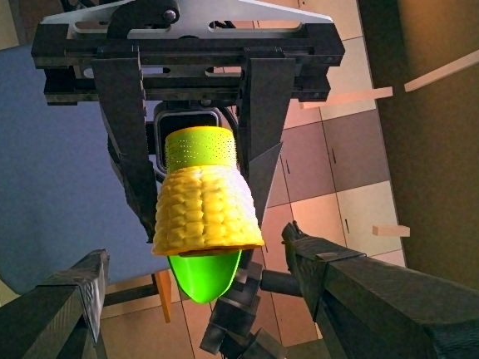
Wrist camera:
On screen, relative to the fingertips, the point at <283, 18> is higher.
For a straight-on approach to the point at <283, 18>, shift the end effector 5.2 cm to the right and 6.1 cm up.
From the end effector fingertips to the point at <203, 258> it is 2.9 cm.
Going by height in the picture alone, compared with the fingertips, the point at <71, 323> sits lower.
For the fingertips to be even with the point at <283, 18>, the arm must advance 10.7 cm.
